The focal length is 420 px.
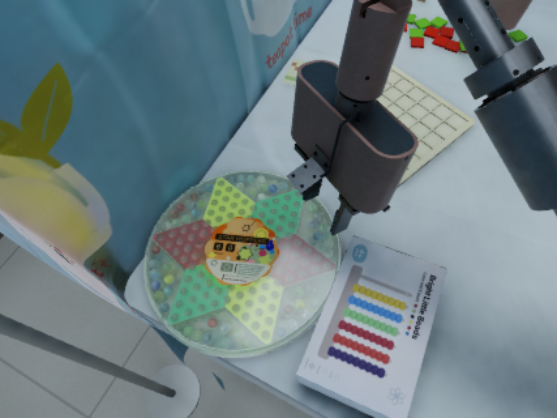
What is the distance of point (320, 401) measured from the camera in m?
0.51

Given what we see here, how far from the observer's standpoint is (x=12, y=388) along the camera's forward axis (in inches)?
50.28

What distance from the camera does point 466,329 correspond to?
0.53 metres

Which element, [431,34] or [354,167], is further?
[431,34]

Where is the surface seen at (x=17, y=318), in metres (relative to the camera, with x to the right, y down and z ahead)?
(-0.844, 0.353, 1.389)

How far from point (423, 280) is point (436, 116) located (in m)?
0.33

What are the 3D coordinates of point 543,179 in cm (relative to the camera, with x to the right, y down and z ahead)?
(18.6, -2.1, 28.8)

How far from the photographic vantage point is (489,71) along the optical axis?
0.935ft

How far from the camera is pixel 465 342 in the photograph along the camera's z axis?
1.716 feet

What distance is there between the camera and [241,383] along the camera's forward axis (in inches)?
48.13

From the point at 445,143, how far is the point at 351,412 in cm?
43.2

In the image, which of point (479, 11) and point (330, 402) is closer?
point (479, 11)

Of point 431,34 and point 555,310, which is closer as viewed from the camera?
point 555,310

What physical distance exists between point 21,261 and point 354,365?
1.42 meters

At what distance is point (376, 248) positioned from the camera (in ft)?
1.75

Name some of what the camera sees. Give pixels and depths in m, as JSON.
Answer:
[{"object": "white bead toy box", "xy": [369, 319], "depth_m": 0.489}]

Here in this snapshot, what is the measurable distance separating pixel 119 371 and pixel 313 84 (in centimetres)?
75.4

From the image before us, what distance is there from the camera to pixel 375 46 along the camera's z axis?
0.32 metres
